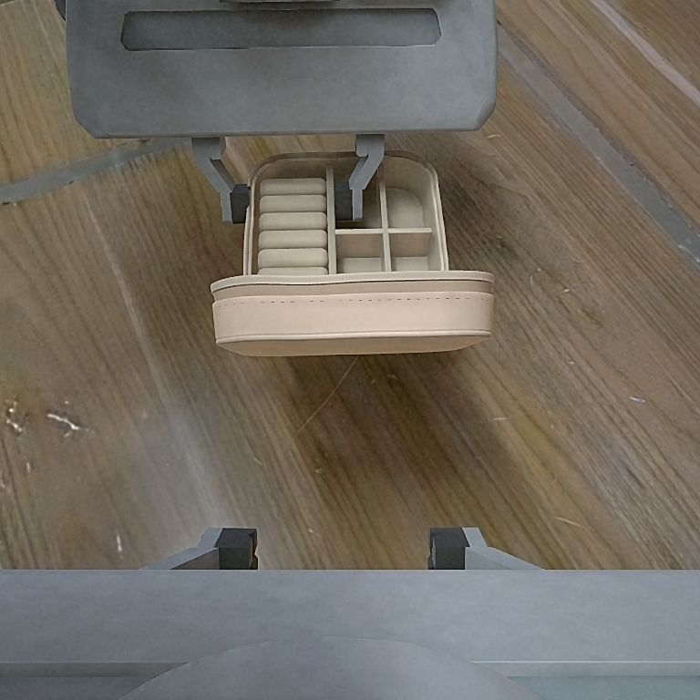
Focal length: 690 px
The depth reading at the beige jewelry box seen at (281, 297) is 22.6 cm.
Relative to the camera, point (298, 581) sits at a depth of 14.8 cm.
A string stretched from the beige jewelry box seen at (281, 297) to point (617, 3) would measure 52.0 cm.
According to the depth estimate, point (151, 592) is 14.3 cm from the camera.
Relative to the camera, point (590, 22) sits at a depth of 57.4 cm.
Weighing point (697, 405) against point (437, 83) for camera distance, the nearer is point (437, 83).
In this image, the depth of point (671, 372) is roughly 41.5 cm.
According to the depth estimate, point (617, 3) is 58.5 cm from the camera.
